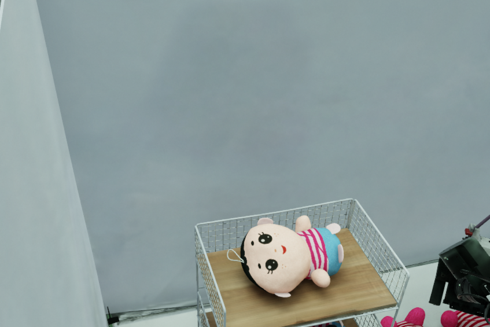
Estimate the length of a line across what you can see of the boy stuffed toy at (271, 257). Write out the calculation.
Actual size ≈ 18.6 cm
Edges: (230, 260), (343, 253)
Size in the image = sqrt((343 - 230)^2 + (260 - 253)^2) = 113 px
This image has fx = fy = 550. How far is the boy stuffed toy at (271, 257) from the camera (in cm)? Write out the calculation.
Depth = focal length * actual size / size in the image = 550 * 18.6 / 113 = 90.5 cm
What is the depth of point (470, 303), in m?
1.114
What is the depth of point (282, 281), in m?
0.863
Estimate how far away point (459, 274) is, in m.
1.032
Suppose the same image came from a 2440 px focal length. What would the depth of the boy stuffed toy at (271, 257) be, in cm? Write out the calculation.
Depth = focal length * actual size / size in the image = 2440 * 18.6 / 113 = 401.6 cm
